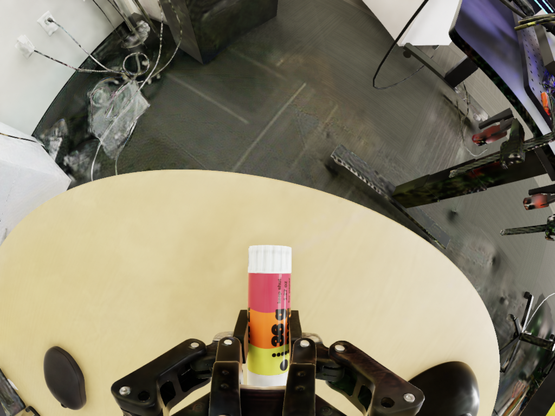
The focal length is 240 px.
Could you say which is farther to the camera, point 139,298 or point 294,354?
point 139,298

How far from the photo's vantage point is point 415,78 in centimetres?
107.1

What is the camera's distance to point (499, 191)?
1048mm

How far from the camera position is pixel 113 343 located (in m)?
0.190

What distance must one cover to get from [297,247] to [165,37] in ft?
4.592

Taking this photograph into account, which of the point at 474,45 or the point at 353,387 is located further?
the point at 474,45

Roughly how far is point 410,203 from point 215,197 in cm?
78.5

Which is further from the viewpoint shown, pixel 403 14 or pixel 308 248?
pixel 403 14

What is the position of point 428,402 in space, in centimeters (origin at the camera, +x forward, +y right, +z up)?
(17.0, 16.8, -21.5)

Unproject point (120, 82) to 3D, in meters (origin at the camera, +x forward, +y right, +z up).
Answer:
(0.960, -0.813, 0.653)

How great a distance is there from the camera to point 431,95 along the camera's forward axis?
1067mm

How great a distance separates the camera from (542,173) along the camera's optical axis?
0.269m

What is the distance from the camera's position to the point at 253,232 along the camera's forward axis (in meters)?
0.213

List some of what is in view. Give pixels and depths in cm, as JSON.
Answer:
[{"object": "glue stick", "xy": [266, 348], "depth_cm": 13.4}, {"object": "black computer mouse", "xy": [65, 369], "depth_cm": 16.2}]

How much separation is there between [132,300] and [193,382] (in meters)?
0.134

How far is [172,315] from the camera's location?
200 mm

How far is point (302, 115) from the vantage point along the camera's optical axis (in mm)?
995

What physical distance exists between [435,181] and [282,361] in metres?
0.663
